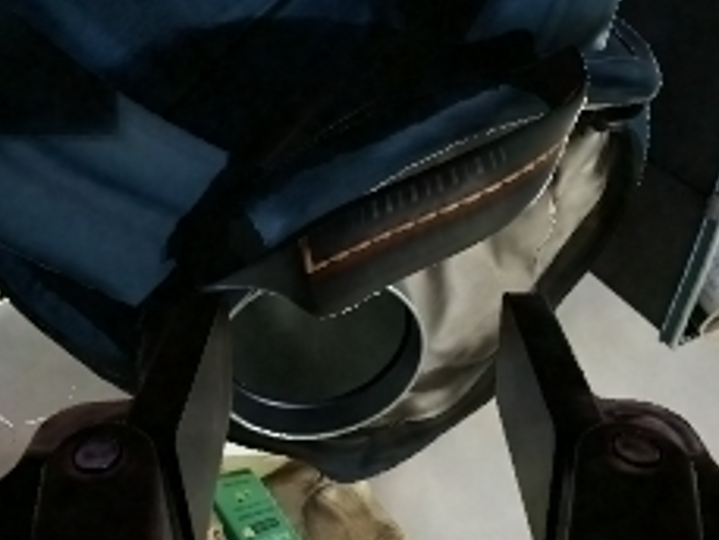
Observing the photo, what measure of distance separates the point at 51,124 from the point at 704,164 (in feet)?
1.06

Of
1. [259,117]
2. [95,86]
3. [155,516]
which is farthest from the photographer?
[259,117]

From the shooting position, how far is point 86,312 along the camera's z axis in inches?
14.52

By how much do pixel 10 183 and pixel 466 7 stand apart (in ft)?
0.62

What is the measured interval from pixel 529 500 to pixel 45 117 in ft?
0.60

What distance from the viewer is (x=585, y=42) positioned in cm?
30.8

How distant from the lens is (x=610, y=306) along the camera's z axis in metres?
1.15

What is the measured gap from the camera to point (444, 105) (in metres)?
0.28

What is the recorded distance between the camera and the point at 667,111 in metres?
0.42

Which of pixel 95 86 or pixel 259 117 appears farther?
pixel 259 117

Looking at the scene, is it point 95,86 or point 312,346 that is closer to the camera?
point 95,86

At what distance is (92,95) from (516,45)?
6.16 inches

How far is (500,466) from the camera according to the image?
1.06 metres

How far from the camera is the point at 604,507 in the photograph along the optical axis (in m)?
0.08

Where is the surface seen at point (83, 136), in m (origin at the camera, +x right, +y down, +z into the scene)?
(-0.083, -0.040, 0.236)

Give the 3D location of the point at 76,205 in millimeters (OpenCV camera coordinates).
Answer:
(-87, -20, 245)

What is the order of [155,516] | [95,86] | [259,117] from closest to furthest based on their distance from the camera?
[155,516], [95,86], [259,117]

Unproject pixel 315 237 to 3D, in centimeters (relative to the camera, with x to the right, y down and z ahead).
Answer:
(-1.2, -1.0, 22.5)

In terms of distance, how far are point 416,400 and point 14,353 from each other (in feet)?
1.20

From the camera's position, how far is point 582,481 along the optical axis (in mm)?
82

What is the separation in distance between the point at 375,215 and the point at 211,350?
4.32 inches

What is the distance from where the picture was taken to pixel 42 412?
0.68 meters

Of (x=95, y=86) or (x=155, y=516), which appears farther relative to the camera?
(x=95, y=86)
